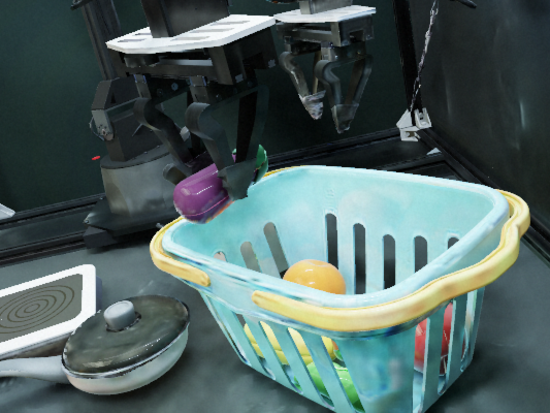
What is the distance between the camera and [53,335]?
1.887 feet

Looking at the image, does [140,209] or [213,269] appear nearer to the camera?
[213,269]

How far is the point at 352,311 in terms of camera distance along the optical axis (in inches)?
12.89

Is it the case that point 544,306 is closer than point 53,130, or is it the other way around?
point 544,306

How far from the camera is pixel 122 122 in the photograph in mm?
819

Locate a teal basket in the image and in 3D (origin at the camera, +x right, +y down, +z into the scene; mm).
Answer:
(367,347), at (55, 84, 361)

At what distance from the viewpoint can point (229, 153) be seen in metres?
0.385

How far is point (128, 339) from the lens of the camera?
512mm

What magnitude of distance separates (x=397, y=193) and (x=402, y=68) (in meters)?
0.530

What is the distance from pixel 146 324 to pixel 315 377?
0.164m

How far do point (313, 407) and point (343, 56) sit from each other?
12.36 inches

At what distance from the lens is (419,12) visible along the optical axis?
0.908 meters

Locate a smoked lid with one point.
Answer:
(90, 354)

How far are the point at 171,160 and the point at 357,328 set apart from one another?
556mm

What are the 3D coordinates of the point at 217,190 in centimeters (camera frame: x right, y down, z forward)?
(-3.9, -1.1, 40.8)

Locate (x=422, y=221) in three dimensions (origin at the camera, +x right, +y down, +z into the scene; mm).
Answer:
(117, 12, 484)

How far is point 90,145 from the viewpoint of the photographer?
102.5 cm

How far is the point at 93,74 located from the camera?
994 mm

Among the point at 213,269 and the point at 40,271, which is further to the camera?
the point at 40,271
